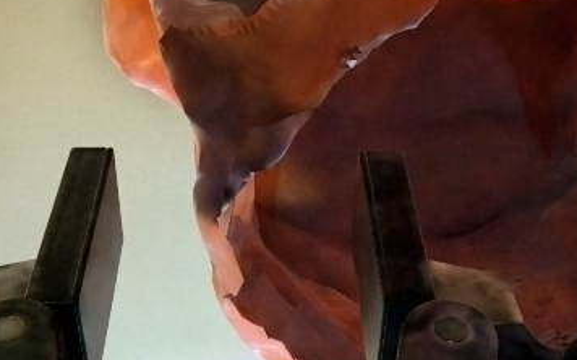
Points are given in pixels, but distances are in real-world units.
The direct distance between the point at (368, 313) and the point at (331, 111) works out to 8.9 inches.
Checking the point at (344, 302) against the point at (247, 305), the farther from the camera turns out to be the point at (344, 302).
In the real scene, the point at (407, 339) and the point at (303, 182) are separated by 9.9 inches, point to point.
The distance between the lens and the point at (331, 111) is 14.1 inches.
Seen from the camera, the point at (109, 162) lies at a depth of 5.7 inches.
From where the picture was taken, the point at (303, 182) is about 14.3 inches away.
